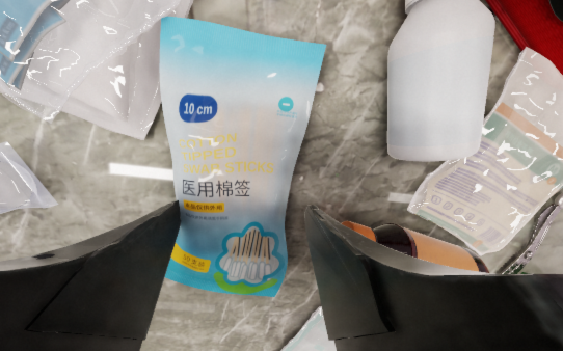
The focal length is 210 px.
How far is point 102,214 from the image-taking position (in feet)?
0.478

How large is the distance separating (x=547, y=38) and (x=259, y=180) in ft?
0.619

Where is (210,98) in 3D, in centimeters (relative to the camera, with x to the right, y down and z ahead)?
(-4.2, -4.5, 12.2)

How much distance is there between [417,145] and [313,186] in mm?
68

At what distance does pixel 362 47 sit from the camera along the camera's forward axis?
0.142 m

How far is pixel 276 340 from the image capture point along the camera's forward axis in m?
0.194

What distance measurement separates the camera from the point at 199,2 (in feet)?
0.408

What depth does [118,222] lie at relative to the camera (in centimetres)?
14.9

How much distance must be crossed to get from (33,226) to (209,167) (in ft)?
0.483

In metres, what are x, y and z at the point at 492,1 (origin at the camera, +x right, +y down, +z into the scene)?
(0.125, -0.103, 0.142)

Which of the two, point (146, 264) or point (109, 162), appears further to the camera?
point (109, 162)

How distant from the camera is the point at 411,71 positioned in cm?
11.7

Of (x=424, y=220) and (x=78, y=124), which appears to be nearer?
(x=78, y=124)

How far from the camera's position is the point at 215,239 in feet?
0.454

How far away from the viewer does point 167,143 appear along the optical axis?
5.52 inches

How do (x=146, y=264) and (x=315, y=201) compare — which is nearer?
(x=146, y=264)

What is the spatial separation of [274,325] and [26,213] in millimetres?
215
